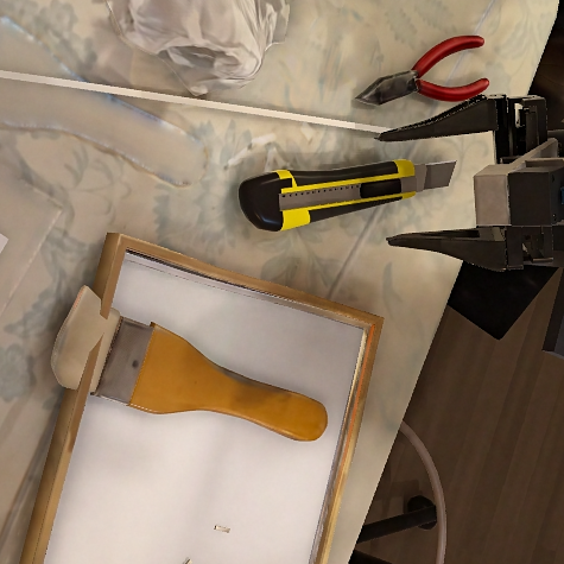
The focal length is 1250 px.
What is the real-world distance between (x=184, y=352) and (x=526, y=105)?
0.25 metres

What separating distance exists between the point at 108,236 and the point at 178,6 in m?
0.14

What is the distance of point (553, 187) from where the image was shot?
0.68 m

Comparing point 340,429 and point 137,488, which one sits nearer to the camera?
point 137,488

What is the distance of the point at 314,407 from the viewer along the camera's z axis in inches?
31.77

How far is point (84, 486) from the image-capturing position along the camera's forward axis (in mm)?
718

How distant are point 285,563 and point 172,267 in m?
0.21

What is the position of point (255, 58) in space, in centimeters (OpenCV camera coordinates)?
(-1.5, -12.9, 72.0)

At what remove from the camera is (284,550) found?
809 mm

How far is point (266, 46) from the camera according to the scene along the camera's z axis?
2.458 feet

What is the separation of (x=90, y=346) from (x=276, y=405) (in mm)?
139

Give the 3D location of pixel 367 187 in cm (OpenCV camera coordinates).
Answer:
(5.6, -6.2, 81.6)

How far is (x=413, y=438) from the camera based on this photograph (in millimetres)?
1863

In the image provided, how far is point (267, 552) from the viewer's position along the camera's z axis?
0.80 meters

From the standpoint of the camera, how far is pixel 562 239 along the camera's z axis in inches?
39.45

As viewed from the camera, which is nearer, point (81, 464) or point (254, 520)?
point (81, 464)

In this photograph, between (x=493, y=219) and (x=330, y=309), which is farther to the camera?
(x=330, y=309)
